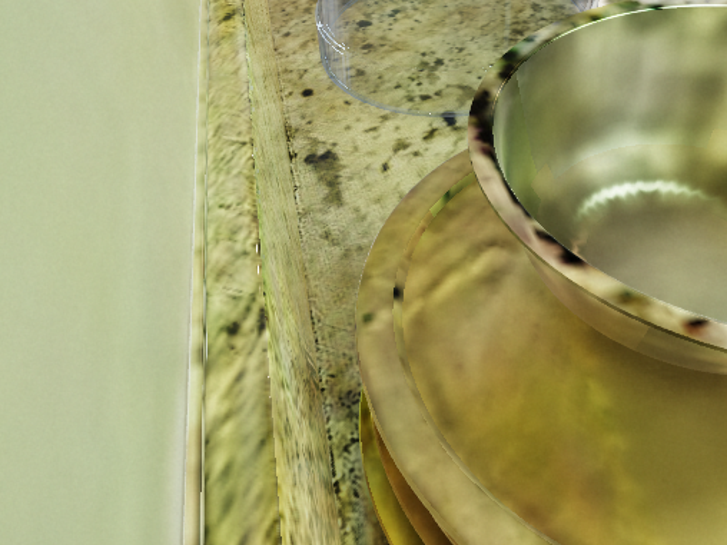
At what distance from the camera does the surface at (550, 180) appear? Use centimetres. Roughly is fine. 19 cm
Find the distance between the surface at (550, 180) and the surface at (671, 188). Use centimetres. Roughly is fine. 5 cm
Distance of the surface at (704, 32) from the lens? Use centimetres. Roughly is fine. 18 cm
